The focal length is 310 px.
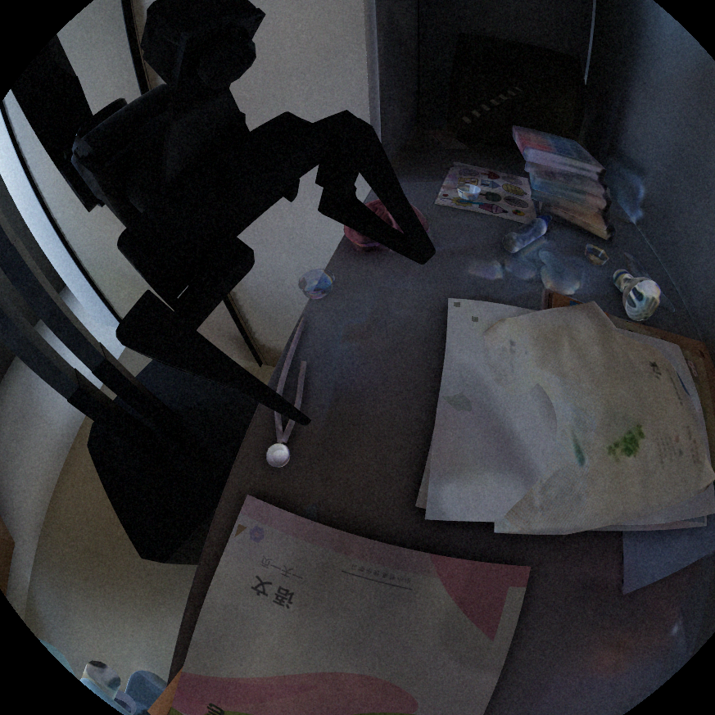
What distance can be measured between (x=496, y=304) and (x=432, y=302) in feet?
0.223

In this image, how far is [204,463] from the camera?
73.5 centimetres

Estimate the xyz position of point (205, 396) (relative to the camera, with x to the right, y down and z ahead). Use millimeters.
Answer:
(-466, 122, 856)

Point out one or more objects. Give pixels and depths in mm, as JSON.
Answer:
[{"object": "crumpled cream sheet", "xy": [602, 393], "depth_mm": 204}, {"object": "white sheet", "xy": [488, 461], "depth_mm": 191}, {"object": "sticker sheet", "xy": [496, 194], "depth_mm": 452}]

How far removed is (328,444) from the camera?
0.234 m

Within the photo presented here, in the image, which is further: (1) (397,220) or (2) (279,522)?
(2) (279,522)

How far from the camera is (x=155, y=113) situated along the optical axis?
0.101 meters

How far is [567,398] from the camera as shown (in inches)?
8.17

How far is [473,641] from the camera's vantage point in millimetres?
125

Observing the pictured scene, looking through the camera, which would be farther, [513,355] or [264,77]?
[264,77]

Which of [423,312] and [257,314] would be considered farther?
[257,314]

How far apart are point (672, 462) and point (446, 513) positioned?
21.6 cm

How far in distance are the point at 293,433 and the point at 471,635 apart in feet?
0.661

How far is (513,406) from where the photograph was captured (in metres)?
0.212

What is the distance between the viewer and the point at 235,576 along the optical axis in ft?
0.534

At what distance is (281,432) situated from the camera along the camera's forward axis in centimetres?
23.7

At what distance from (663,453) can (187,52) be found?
366 millimetres

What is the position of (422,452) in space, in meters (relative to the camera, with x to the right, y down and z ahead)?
(0.049, 0.073, 0.223)
